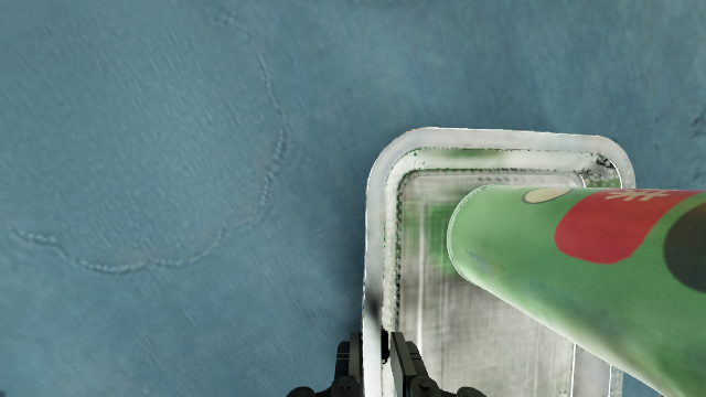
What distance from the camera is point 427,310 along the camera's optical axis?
16.8 cm

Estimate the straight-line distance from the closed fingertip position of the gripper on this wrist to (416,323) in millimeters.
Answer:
34

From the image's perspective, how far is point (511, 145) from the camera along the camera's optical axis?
0.508ft

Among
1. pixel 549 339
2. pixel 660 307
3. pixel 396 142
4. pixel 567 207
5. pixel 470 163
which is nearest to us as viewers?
pixel 660 307

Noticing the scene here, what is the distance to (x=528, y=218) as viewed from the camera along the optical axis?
4.47 inches

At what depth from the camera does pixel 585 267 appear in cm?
8.6

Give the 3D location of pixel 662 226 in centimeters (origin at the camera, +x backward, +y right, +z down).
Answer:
(-7.4, 8.8, 0.8)

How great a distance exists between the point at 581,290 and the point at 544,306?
0.020 metres

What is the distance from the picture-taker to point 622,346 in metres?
0.077

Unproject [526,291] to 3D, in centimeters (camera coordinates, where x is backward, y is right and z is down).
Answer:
(-11.0, 7.4, 4.0)

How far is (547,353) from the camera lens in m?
0.188

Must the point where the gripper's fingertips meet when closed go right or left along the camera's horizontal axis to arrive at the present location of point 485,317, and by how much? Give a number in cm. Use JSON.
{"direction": "right", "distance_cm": 7.7}

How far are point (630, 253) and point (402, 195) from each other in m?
0.100

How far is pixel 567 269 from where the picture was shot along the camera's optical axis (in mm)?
91

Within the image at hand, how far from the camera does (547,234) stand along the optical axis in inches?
4.02

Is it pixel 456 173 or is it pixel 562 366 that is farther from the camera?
pixel 562 366

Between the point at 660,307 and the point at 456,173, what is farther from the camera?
the point at 456,173

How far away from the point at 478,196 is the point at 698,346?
10.3 cm

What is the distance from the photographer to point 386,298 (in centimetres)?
15.0

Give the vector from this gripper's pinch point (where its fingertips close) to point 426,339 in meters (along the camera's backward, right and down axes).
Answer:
(-0.019, 0.034, 0.001)

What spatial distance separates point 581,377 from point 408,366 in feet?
0.541

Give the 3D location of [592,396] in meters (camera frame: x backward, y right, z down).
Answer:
(-0.187, 0.175, 0.144)

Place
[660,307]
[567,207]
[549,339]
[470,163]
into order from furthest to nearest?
1. [549,339]
2. [470,163]
3. [567,207]
4. [660,307]

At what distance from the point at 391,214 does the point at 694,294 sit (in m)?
0.108

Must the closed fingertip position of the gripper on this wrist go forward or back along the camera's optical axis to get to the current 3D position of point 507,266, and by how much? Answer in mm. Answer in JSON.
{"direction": "back", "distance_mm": 33}

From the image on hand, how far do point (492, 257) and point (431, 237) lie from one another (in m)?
0.042

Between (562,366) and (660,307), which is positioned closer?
(660,307)
